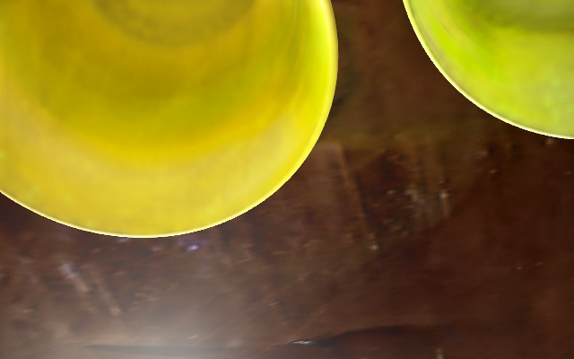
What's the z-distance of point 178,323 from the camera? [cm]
27.4 centimeters
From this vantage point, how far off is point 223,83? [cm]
18.1 centimeters
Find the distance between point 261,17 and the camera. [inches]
7.4 inches
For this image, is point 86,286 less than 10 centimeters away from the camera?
no
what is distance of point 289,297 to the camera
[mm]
269 millimeters
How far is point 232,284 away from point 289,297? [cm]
2.3 centimeters
